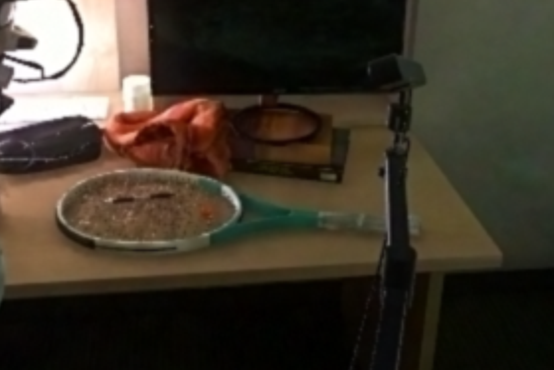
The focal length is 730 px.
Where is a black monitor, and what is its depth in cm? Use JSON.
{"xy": [220, 42], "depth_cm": 151.1}
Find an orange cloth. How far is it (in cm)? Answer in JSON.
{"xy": [153, 151], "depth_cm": 152.9}
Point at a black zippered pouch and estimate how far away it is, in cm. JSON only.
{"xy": [54, 141], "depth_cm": 158.5}
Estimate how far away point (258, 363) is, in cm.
209.8
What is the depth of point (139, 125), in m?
1.663
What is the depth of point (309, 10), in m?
1.494
